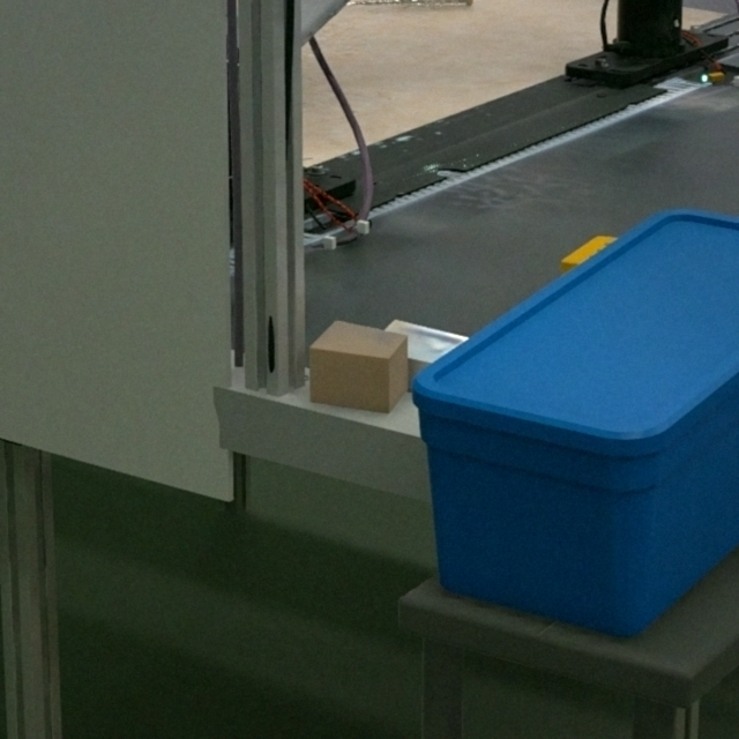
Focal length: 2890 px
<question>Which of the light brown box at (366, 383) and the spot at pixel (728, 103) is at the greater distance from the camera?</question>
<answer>spot at pixel (728, 103)</answer>
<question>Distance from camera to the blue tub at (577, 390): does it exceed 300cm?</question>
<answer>Nope.</answer>
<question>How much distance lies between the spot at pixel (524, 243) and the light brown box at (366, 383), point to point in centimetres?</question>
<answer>39</answer>
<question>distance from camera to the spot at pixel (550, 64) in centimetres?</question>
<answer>279</answer>
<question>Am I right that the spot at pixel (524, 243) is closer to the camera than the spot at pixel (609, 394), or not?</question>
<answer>Nope.</answer>
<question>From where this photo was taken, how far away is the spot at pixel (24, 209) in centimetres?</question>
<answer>200</answer>
